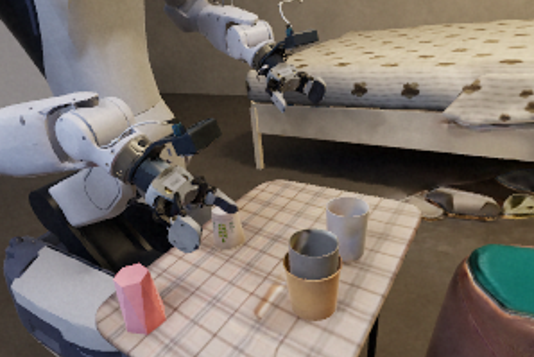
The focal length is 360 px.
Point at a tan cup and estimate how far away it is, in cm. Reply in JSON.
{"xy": [318, 302], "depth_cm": 52.7}
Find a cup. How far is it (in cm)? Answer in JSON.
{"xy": [305, 252], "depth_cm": 57.2}
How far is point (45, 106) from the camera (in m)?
0.502
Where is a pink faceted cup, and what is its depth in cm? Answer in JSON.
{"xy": [140, 295], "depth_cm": 54.3}
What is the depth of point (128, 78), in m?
0.717
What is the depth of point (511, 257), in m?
0.674
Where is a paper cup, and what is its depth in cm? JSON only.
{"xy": [233, 239], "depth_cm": 73.0}
